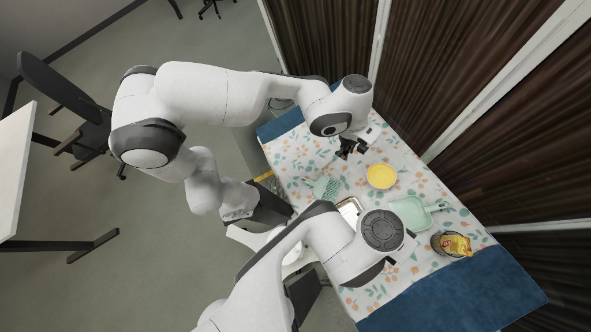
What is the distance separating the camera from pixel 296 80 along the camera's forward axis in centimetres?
51.2

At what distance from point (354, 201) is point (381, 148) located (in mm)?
283

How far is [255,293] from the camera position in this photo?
25.3 cm

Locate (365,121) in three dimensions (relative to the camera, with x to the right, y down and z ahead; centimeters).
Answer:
(19.2, -12.3, 54.3)

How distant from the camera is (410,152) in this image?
884 millimetres

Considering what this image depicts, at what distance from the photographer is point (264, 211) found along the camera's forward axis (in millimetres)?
1035

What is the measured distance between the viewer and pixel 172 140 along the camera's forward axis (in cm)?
35.7

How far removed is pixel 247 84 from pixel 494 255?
38.10 inches

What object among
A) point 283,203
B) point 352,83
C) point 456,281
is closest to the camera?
point 352,83

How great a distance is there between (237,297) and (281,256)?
84 mm

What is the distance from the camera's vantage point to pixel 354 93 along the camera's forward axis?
44.9cm

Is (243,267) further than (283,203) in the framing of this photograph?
No

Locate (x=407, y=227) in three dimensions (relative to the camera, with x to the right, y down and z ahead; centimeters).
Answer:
(44.3, 24.3, 77.8)

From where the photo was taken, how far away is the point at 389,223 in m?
0.330

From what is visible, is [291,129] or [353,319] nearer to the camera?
[353,319]

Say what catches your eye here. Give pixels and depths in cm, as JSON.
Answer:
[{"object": "black mesh pen holder", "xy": [437, 237], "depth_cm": 69.5}, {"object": "green dustpan", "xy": [413, 217], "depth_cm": 78.7}, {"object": "green brush", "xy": [318, 185], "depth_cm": 92.5}]

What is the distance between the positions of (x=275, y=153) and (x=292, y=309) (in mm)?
693

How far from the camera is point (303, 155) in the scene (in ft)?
3.303
